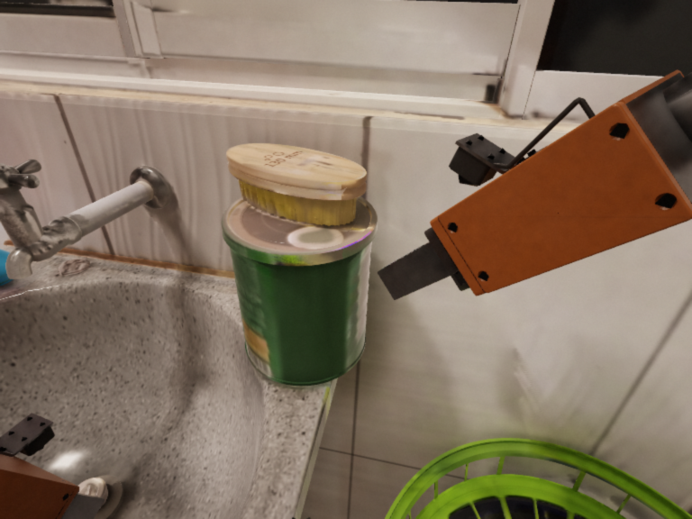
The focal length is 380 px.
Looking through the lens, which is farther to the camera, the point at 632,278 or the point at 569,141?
the point at 632,278

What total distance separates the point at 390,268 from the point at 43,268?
0.49 metres

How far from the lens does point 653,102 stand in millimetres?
148

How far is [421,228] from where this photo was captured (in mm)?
411

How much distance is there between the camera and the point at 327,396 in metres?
0.35

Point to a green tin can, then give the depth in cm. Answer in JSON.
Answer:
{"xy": [316, 244], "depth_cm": 29.1}

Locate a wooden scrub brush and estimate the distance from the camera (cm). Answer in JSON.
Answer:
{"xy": [266, 176], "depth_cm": 29.8}

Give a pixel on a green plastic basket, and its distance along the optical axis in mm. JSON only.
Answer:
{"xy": [591, 511], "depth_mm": 528}

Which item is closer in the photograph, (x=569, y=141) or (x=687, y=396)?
(x=569, y=141)

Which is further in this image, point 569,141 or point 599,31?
point 599,31

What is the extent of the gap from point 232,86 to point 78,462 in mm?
480

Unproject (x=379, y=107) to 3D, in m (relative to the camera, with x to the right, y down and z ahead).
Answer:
(0.033, -0.148, 0.371)

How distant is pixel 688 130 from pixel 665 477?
2.009ft

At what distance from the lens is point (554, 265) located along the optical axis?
0.15m

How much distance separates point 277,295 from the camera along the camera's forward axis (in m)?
0.30

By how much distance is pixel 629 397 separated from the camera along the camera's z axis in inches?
18.79

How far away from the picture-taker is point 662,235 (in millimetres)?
364

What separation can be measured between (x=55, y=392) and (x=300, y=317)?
39.7 centimetres

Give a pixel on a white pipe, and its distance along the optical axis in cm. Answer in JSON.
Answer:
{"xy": [147, 186], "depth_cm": 43.0}

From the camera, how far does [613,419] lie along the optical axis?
1.648ft

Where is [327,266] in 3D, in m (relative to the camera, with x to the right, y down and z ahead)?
(-0.014, 0.005, 0.291)
